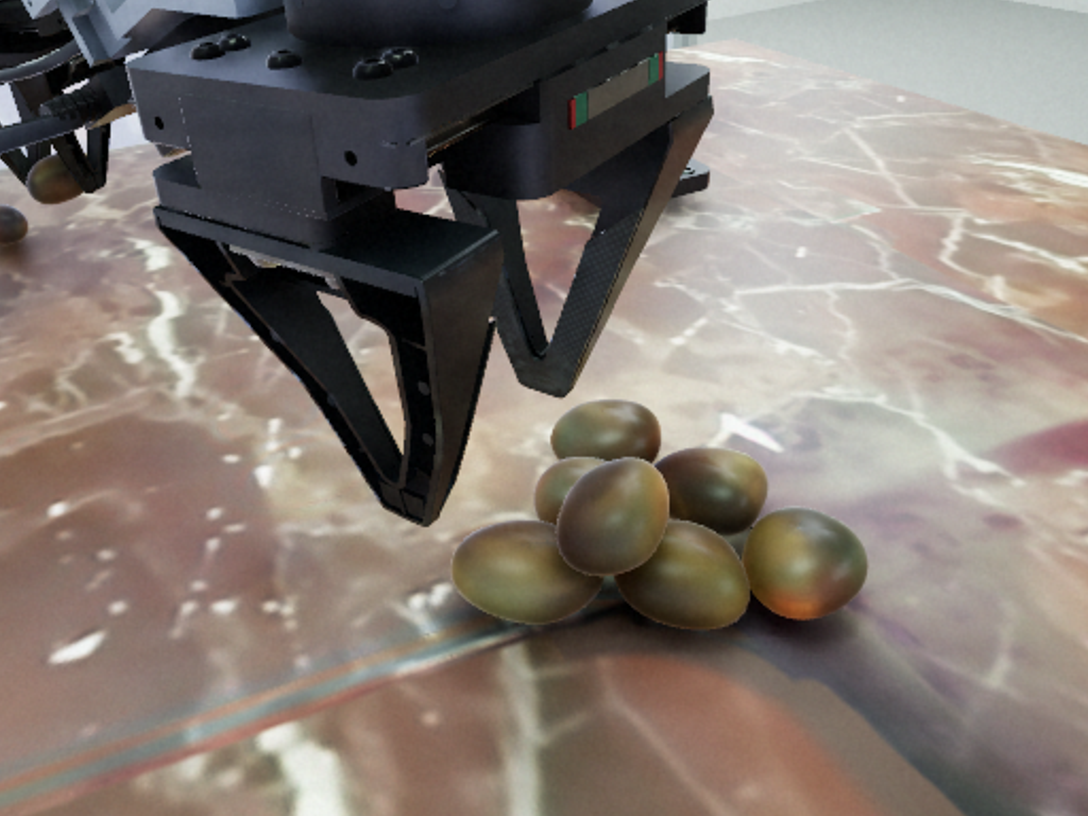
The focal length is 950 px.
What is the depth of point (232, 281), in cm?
17.9
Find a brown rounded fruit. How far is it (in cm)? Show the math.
Pixel: (528, 559)
Endpoints: (479, 529), (564, 618)
Apparent span = √((564 − 479)² + (618 − 529)²) = 123 px
True span ≈ 3.6 cm
Distance = focal length × true span / apparent span = 950 × 3.6 / 123 = 27.8 cm
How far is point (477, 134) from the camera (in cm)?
15.8
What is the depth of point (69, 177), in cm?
49.6
